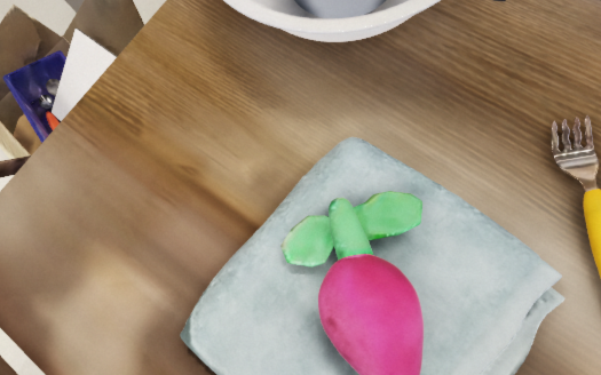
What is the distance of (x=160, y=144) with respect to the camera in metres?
0.353

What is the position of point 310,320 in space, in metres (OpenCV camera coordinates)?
(0.006, 0.081, 0.277)

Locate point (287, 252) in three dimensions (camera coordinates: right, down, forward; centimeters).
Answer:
(-0.8, 4.0, 27.8)

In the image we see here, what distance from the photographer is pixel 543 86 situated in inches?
12.84

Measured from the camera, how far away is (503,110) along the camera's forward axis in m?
0.324

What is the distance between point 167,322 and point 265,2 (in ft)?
0.825

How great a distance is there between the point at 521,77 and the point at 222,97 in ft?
0.719

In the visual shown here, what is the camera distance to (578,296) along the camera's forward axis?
281 millimetres

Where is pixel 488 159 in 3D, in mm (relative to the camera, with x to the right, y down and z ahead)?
(127, -19, 315)

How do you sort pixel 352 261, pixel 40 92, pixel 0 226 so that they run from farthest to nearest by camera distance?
pixel 40 92
pixel 0 226
pixel 352 261

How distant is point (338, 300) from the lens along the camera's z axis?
9.38 inches

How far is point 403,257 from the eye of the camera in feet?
0.915

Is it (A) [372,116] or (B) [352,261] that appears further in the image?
(A) [372,116]

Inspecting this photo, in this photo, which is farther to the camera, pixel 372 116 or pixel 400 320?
pixel 372 116

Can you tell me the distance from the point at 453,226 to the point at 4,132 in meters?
1.071

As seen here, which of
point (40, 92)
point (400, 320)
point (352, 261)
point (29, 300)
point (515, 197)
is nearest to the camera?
point (400, 320)

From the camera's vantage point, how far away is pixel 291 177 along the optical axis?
0.330 metres

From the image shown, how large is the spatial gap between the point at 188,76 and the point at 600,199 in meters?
0.301

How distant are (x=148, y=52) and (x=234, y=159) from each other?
128 millimetres

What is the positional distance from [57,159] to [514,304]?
0.342 meters

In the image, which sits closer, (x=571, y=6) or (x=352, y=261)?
(x=352, y=261)

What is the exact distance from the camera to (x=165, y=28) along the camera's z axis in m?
0.387

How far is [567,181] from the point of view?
0.304 m
